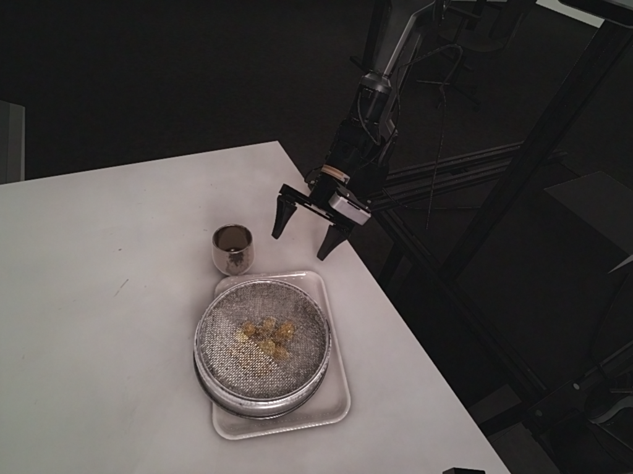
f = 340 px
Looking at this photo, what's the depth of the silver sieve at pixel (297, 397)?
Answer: 44.9 centimetres
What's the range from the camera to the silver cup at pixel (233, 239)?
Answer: 62.9 centimetres
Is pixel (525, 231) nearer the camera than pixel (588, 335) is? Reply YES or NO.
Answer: NO
